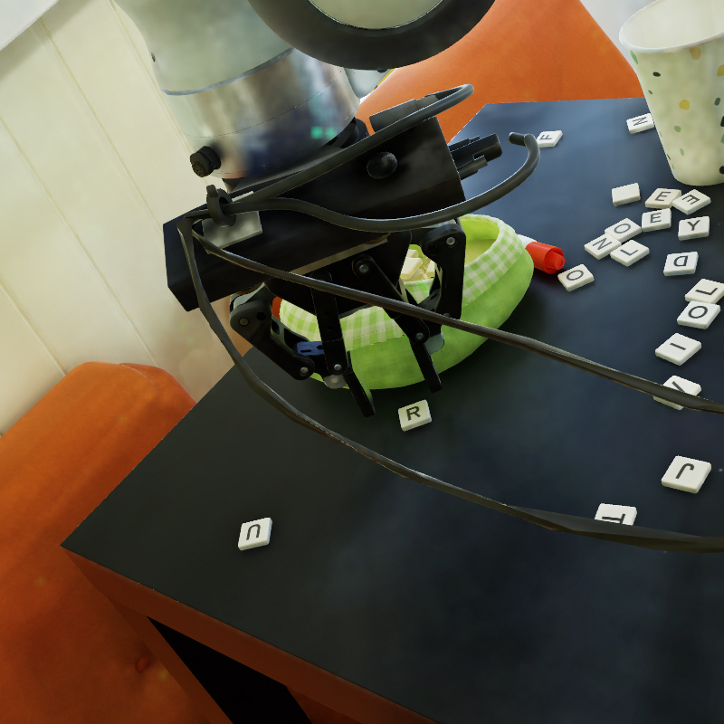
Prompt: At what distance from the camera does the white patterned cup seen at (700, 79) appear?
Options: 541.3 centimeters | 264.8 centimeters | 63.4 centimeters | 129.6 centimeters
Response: 63.4 centimeters

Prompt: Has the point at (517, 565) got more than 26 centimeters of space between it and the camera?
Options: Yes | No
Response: Yes

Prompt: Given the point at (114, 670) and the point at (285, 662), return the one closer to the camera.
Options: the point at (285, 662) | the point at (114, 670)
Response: the point at (285, 662)

